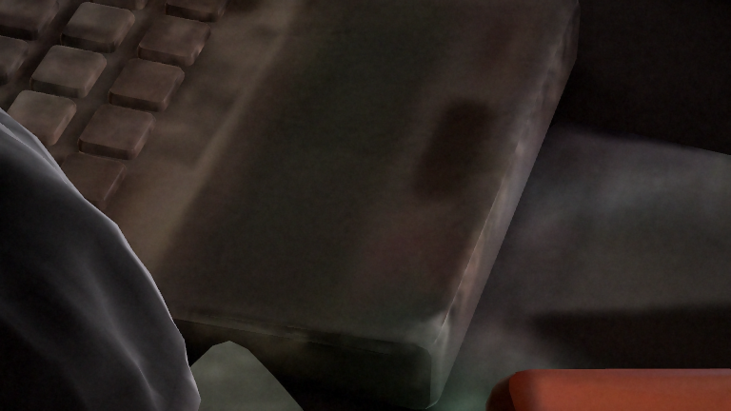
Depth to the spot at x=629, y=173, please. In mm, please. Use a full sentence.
Seen from the camera, the spot at x=629, y=173 lies at a depth of 498 mm.

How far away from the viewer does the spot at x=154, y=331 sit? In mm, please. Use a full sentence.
The estimated depth of the spot at x=154, y=331 from the camera is 361 mm.

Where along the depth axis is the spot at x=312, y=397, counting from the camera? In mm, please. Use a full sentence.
As far as I can tell, the spot at x=312, y=397 is 449 mm from the camera.

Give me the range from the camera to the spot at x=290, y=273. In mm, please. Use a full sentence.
Relative to the camera, the spot at x=290, y=273 sits at a depth of 452 mm.

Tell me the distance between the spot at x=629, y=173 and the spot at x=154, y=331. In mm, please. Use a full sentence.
The spot at x=629, y=173 and the spot at x=154, y=331 sit about 165 mm from each other.

